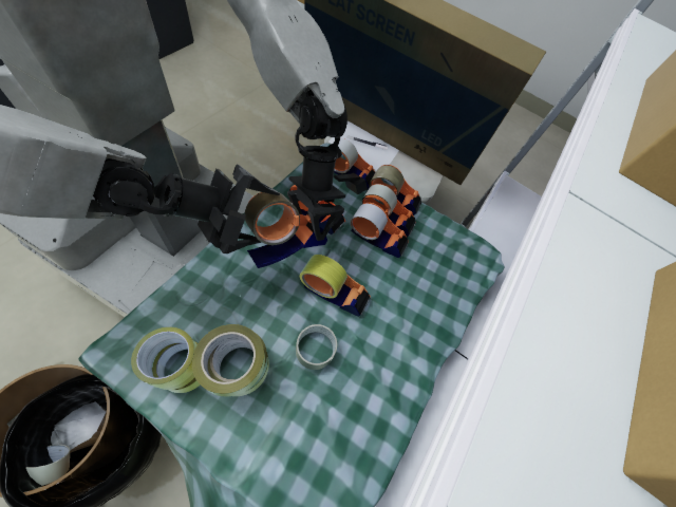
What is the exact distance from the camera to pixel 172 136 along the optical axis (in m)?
1.070

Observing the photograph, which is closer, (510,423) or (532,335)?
(510,423)

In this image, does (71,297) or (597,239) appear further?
(71,297)

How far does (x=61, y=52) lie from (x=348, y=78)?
0.711 meters

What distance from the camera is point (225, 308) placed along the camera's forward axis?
29.51 inches

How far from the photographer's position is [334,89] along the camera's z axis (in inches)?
20.99

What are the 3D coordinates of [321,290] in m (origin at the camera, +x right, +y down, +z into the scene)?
(-0.034, 0.086, 0.782)

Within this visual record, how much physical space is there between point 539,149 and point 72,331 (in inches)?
90.81

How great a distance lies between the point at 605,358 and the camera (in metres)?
0.293

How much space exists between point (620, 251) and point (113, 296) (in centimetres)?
107.8

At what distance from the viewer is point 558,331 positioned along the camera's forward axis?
0.300m

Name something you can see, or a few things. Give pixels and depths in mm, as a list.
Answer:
- brown tape roll (268, 200): 589 mm
- tape dispenser (297, 243): 671 mm
- yellow tape roll (330, 268): 723 mm

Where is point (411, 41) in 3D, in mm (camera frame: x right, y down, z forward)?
(184, -521, 820)

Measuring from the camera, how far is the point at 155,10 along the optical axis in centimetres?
161.3

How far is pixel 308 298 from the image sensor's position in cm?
78.6

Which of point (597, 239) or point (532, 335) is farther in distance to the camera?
point (597, 239)

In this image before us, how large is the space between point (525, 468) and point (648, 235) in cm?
32.5

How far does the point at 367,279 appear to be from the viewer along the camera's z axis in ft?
2.725
